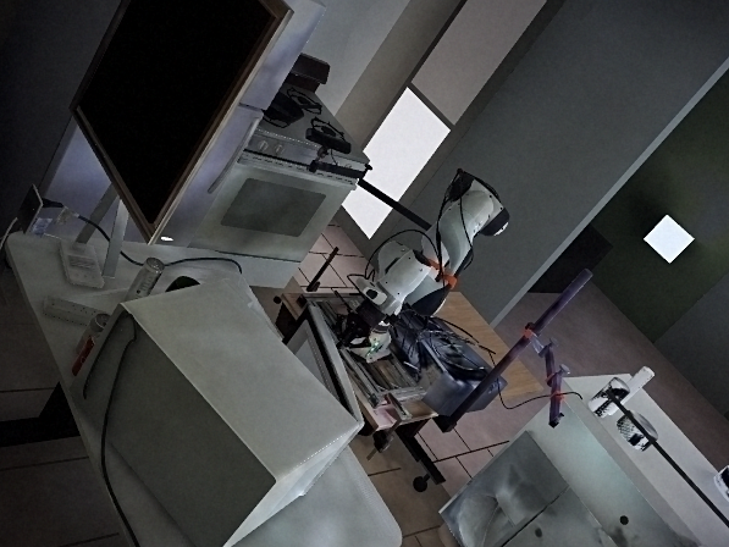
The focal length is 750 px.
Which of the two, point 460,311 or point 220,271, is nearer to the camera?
point 220,271

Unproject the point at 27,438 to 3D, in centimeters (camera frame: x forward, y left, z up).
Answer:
(249.1, 112.3, -55.1)

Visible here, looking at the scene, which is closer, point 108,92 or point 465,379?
point 108,92

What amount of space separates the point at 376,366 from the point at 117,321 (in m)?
1.12

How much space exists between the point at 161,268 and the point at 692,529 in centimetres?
202.6

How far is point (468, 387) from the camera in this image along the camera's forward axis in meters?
2.59

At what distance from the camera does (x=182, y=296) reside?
1.79 meters

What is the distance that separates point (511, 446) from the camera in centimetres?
313.8

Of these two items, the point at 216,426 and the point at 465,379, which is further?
the point at 465,379

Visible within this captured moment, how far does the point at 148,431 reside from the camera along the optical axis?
165.2cm

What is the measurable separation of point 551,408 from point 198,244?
6.698ft

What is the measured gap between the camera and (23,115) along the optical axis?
2942 millimetres

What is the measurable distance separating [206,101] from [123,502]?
88.0cm

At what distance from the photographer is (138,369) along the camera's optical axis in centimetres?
163.8

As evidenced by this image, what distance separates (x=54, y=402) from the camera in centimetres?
249.0

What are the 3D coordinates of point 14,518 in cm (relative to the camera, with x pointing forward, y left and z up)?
(228.1, 107.0, -74.8)

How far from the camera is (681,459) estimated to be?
305.8cm
